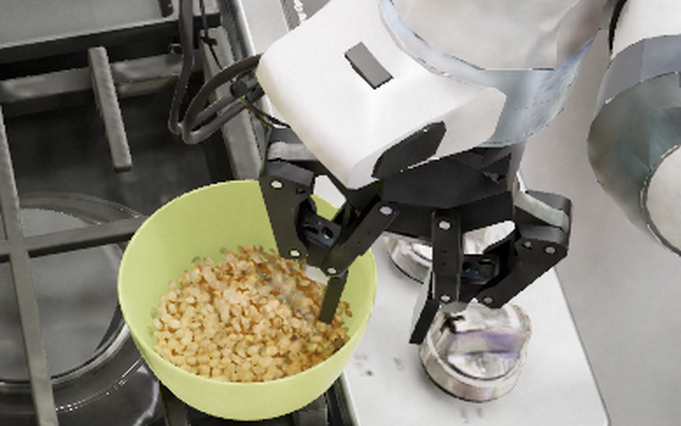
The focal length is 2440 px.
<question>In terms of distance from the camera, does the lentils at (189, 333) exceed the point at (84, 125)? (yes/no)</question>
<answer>No.</answer>
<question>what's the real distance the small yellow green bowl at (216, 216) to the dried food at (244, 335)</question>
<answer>It comes to 0.060 m.</answer>
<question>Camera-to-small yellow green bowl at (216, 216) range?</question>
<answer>The camera is 1.167 m from the small yellow green bowl at (216, 216).</answer>
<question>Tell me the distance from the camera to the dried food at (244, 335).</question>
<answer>Around 1.152 m.</answer>
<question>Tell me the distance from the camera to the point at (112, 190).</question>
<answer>About 1.304 m.</answer>
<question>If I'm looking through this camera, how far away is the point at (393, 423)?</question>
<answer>Maybe 1.159 m.</answer>
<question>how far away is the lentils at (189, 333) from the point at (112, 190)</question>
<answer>It's about 0.180 m.</answer>
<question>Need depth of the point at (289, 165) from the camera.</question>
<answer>1.032 m, roughly.</answer>
